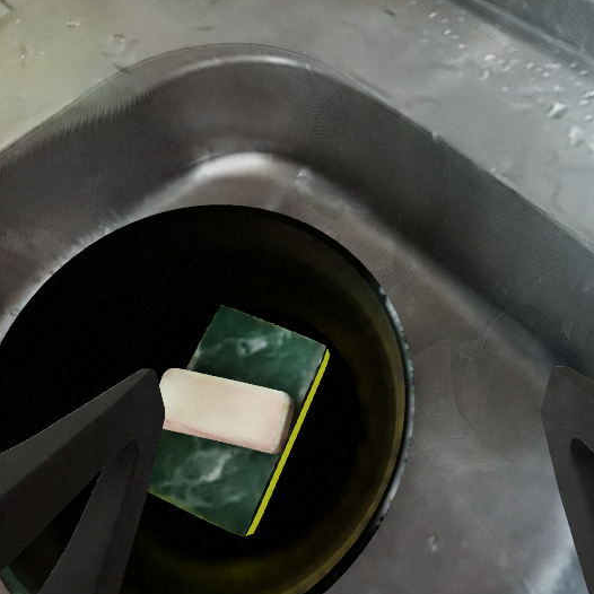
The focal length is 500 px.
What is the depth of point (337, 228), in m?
0.369
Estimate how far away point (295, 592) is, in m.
0.213
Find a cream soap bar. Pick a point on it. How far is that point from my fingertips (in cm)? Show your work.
Where the fingertips would meet: pixel (350, 389), depth: about 11.2 cm
Cream soap bar: pixel (221, 418), depth: about 27.0 cm
Ahead = object depth - fingertip depth = 27.0 - 11.2 = 15.8 cm
Right of the fingertips: about -6.6 cm
Down from the fingertips: about 5.1 cm
Distance = sqrt(ahead^2 + right^2 + down^2) = sqrt(15.8^2 + (-6.6)^2 + 5.1^2) = 17.9 cm
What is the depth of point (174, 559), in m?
0.274
